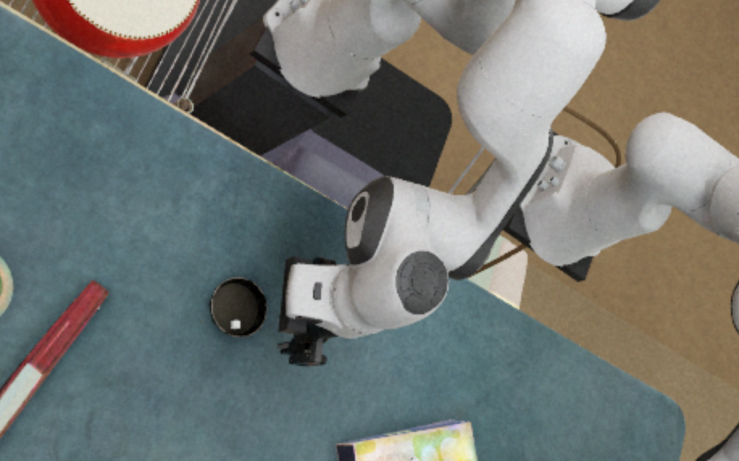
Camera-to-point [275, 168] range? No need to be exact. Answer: The distance from the camera to point [275, 168] is 6 feet.
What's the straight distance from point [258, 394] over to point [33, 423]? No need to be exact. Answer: The distance of point [258, 394] from point [33, 423] is about 1 foot.
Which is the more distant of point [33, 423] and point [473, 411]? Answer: Seen from the camera, of point [33, 423] and point [473, 411] the further one is point [473, 411].
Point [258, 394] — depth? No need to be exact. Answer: Point [258, 394] appears at a camera distance of 6 feet.
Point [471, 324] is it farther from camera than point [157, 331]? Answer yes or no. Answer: yes
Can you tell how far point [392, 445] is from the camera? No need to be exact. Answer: The distance from the camera to point [392, 445] is 6 feet.
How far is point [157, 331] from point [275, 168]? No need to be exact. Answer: In the real scene, point [157, 331] and point [275, 168] are separated by 1 foot, point to point.
